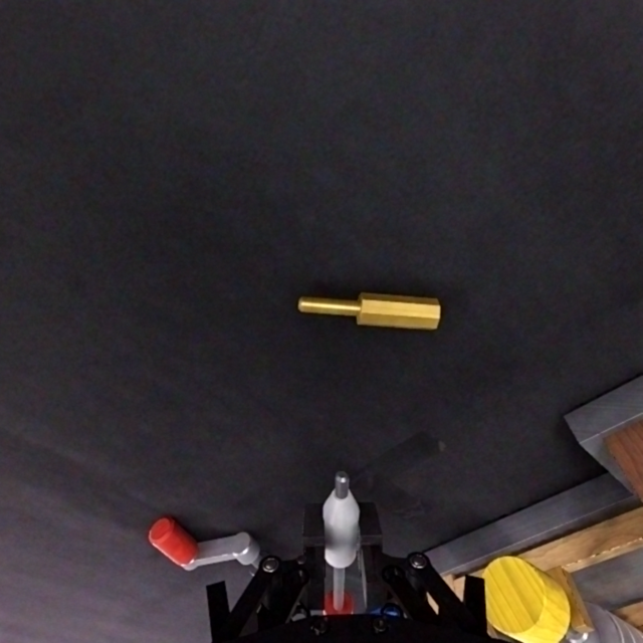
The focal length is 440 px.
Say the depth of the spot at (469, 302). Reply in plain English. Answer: Roughly 15.2 centimeters from the viewpoint.
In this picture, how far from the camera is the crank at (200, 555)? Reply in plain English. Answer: About 24.0 centimeters from the camera.
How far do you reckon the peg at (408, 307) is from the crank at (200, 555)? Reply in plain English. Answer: 18.9 centimeters or so.
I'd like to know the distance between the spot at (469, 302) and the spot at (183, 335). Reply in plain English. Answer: ~10.2 centimeters
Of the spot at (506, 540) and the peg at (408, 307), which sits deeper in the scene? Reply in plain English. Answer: The spot at (506, 540) sits farther back.
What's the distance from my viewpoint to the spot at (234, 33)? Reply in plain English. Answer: That's 10.4 centimeters.
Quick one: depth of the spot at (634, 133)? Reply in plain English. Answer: Close to 11.9 centimeters.
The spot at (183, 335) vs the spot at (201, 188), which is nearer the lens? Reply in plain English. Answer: The nearer one is the spot at (201, 188).
